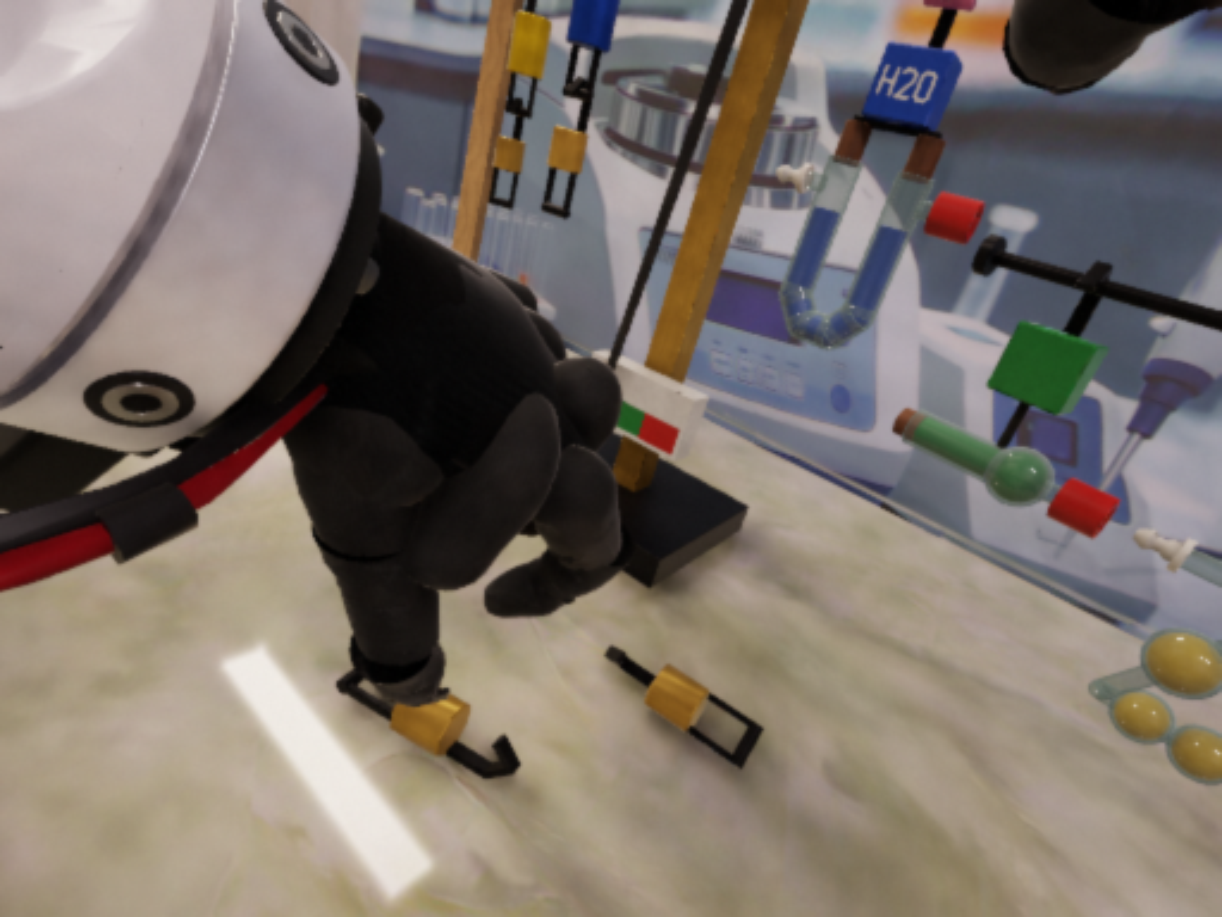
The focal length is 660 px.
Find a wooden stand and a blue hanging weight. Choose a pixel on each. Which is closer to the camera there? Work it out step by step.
Wooden stand: at (650, 416), depth ≈ 39.2 cm
Blue hanging weight: at (595, 15), depth ≈ 34.9 cm
Compare the depths: 34.9 < 39.2
Answer: blue hanging weight
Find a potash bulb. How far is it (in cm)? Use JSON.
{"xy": [1196, 662], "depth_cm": 22.4}
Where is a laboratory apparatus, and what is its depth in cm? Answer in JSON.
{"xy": [1122, 297], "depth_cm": 23.6}
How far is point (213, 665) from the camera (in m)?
0.253
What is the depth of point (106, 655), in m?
0.244
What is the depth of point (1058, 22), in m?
0.111
